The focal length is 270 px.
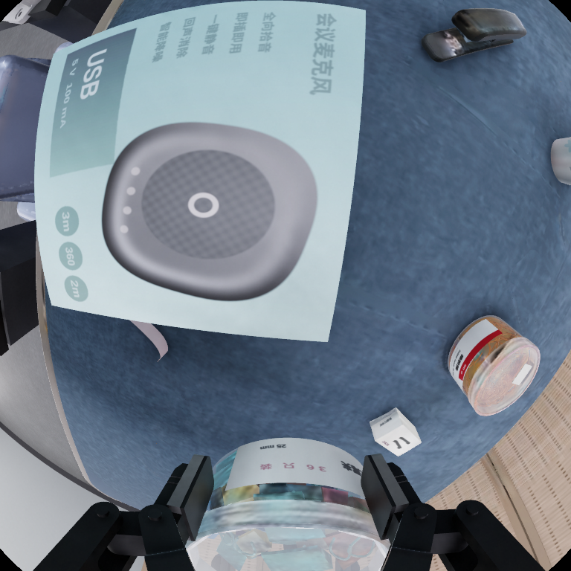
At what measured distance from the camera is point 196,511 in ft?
0.242

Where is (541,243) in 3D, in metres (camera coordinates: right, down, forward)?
(0.281, -0.046, 0.195)

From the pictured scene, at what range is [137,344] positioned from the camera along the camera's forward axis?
0.804 feet

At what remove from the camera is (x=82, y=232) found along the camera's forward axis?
0.110 meters

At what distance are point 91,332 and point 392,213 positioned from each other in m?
0.326

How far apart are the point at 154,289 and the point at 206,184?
0.188ft

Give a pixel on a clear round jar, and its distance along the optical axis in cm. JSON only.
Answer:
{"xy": [268, 461], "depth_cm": 10.8}

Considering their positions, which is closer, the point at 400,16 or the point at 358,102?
the point at 358,102

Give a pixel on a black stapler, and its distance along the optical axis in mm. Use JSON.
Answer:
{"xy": [432, 42], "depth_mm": 130}

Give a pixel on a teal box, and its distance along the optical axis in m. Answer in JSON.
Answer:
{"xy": [151, 204], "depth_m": 0.106}

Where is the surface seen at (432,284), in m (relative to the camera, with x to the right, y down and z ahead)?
(0.132, -0.001, 0.215)

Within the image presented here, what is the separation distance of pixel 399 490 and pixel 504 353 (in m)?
0.175

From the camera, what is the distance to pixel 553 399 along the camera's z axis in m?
0.485

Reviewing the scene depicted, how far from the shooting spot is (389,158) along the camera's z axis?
0.180 m

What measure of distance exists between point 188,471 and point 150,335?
0.172 m

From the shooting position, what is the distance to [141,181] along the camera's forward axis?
0.334 feet

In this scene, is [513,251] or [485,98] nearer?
[485,98]

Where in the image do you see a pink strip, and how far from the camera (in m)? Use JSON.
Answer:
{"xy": [162, 344], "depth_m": 0.237}

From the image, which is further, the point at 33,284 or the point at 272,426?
the point at 33,284

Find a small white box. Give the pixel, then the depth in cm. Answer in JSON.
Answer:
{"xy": [404, 432], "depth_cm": 24.8}

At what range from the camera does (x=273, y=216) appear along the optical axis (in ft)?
0.354

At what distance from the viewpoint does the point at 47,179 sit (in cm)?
9.8
